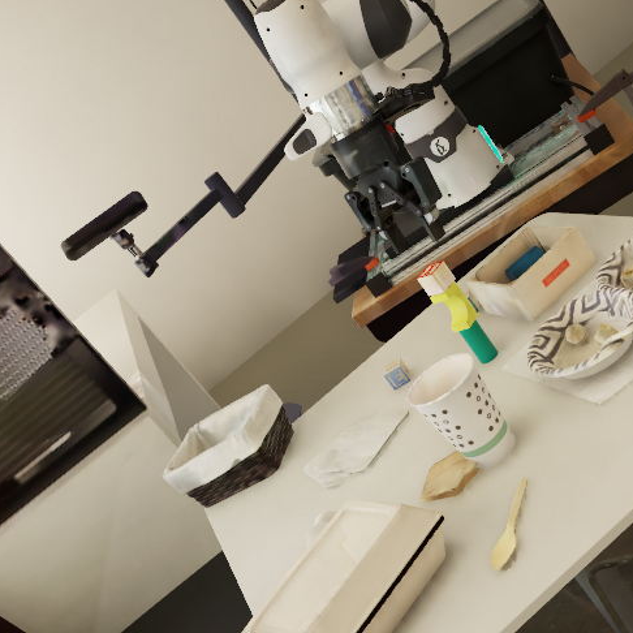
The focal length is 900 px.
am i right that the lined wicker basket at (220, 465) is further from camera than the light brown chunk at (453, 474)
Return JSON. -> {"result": true}
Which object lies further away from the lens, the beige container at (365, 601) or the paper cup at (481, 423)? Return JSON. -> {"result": "paper cup"}
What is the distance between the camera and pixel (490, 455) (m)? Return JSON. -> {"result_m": 0.996}
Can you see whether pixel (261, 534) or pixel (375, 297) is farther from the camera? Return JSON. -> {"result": "pixel (375, 297)"}
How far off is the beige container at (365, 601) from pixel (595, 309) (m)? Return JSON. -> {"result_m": 0.476}
